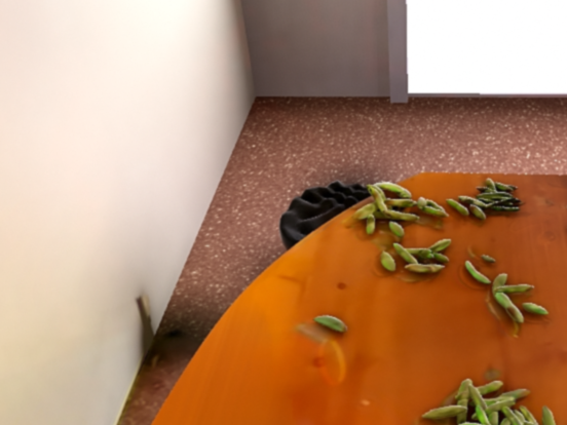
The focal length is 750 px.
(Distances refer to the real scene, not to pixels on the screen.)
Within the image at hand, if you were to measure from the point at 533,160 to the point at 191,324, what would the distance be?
1.16m

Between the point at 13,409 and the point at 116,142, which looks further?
the point at 116,142

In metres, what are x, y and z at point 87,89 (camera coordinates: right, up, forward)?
(-0.393, 0.247, 1.510)

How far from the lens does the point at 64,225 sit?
143.6 cm

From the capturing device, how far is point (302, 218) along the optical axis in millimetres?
1973

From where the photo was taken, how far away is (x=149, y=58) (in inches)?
71.20

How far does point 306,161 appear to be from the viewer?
242.1 cm

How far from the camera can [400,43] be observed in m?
2.50

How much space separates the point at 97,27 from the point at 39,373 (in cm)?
69.5

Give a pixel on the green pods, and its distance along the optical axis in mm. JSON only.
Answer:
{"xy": [427, 205], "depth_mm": 954}

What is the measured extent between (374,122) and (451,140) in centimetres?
28.0

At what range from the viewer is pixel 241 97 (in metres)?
2.61

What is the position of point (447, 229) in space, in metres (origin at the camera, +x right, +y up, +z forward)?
(0.203, -0.021, 0.924)

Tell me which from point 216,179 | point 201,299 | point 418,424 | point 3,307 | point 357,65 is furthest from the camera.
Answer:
point 357,65

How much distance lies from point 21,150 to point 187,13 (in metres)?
0.91

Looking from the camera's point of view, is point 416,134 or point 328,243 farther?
point 416,134

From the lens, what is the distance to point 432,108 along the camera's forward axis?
2589 mm

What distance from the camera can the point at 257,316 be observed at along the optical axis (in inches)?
33.28
